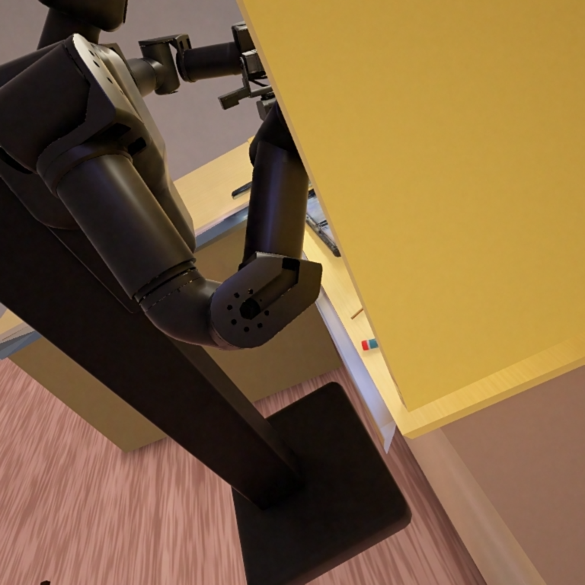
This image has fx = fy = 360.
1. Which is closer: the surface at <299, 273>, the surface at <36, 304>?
surface at <299, 273>
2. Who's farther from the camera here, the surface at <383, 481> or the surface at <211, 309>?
surface at <383, 481>
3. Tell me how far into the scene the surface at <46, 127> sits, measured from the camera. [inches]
14.6
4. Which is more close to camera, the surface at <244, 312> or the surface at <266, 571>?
surface at <244, 312>
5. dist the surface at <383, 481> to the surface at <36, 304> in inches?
42.9
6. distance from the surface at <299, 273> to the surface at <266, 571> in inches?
45.1
